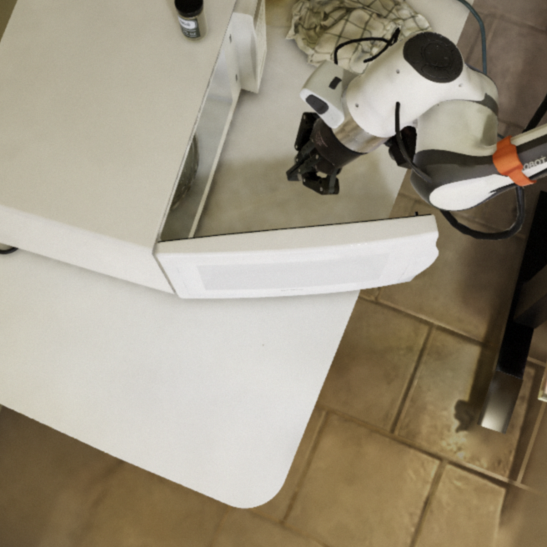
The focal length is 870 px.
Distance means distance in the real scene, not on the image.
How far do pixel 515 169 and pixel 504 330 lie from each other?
1.208 metres

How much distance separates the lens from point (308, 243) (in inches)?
51.36

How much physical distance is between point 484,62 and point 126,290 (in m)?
0.889

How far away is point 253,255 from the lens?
1.305 metres

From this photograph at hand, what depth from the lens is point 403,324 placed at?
234.2cm

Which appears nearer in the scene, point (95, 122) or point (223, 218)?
point (95, 122)

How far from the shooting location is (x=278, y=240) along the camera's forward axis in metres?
1.307

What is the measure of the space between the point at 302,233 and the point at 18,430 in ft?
4.290

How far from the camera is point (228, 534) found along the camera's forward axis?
2219 mm

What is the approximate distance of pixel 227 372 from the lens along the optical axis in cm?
156.6

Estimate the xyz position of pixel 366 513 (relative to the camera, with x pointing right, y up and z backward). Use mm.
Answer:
(231, -600, -2227)

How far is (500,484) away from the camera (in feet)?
7.344

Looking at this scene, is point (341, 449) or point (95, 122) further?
point (341, 449)

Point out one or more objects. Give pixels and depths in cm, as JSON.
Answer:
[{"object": "white microwave", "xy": [122, 107], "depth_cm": 136.6}]

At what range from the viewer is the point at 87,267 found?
1.587 meters

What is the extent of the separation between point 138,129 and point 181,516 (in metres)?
1.217

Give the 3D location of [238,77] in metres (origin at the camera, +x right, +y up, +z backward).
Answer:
(-0.067, 0.370, -1.622)

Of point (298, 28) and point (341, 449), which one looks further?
point (341, 449)
